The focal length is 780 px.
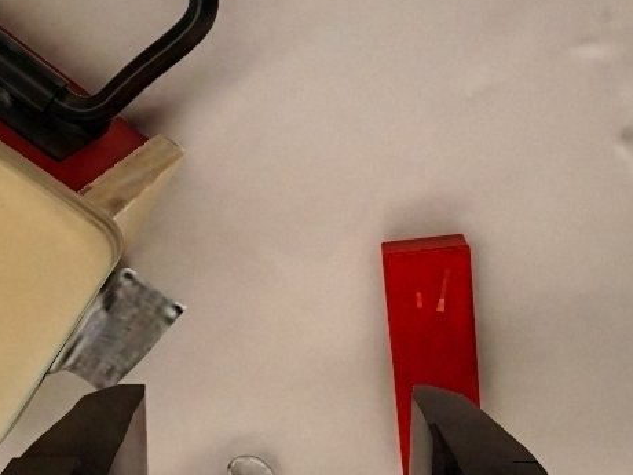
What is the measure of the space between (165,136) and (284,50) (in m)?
0.050

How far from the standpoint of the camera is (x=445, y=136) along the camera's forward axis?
264mm

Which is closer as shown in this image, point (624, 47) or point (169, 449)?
point (624, 47)

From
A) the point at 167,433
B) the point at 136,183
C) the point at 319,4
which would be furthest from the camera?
the point at 167,433

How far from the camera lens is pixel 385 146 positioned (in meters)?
0.266

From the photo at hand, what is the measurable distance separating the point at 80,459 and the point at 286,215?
160mm

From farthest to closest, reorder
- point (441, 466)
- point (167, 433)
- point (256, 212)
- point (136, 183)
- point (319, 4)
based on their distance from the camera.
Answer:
point (167, 433)
point (256, 212)
point (319, 4)
point (136, 183)
point (441, 466)

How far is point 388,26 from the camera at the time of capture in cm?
25.4

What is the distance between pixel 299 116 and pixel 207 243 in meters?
0.057

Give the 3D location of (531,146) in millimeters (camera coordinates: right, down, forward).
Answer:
(72, -31, 265)

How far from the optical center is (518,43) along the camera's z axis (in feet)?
0.835

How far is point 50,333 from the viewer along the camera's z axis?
17.5cm

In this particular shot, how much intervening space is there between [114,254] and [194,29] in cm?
7.4

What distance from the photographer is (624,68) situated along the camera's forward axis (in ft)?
0.840

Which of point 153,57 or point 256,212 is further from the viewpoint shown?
point 256,212

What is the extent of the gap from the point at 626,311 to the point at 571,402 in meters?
0.040

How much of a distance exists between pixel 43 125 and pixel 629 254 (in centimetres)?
19.8

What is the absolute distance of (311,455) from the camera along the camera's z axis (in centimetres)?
30.4

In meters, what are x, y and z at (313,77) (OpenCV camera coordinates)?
(-0.001, -0.053, 0.259)

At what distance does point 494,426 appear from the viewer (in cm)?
13.6

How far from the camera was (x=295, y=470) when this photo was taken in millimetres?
306

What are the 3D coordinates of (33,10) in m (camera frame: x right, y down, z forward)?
(-0.094, -0.076, 0.255)
